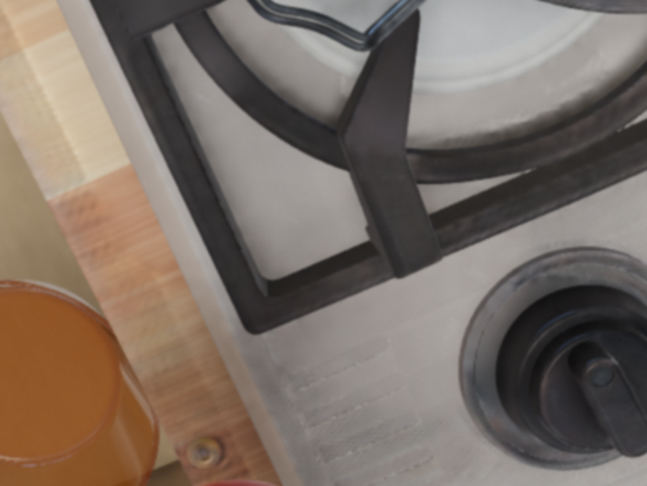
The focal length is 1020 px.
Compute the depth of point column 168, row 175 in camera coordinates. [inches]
7.6 in
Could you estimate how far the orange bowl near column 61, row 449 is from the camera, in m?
0.317 m
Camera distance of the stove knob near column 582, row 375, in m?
0.194 m
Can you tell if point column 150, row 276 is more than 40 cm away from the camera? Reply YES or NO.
NO
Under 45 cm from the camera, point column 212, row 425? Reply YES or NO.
YES
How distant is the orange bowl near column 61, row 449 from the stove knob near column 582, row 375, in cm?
18.3 cm
